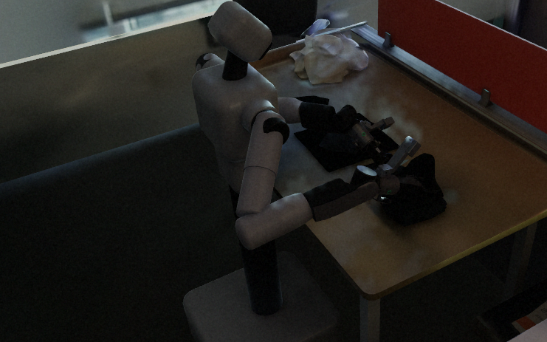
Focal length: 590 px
Q1. Please tell me the depth of the black cloth @ x=439, y=203 as seen from the camera.
A: 1.93 m
B: 2.87 m
A1. A

Q2. What's the distance from my viewpoint to the surface at x=234, y=122?
A: 7.72 m
B: 4.64 m
C: 2.79 m
D: 1.68 m
A2. D

Q3. Check which of the surface at x=421, y=193 and the surface at x=297, y=301 is farther from the camera.
A: the surface at x=297, y=301
B: the surface at x=421, y=193
A3. A

Q4. Camera-wise, the surface at x=314, y=301 or the surface at x=330, y=122, which is closer?
A: the surface at x=314, y=301
B: the surface at x=330, y=122
A4. B

Q5. How far does the camera sit from the surface at x=273, y=260?
A: 0.72 m
B: 1.25 m
C: 2.16 m
D: 0.42 m
A5. C

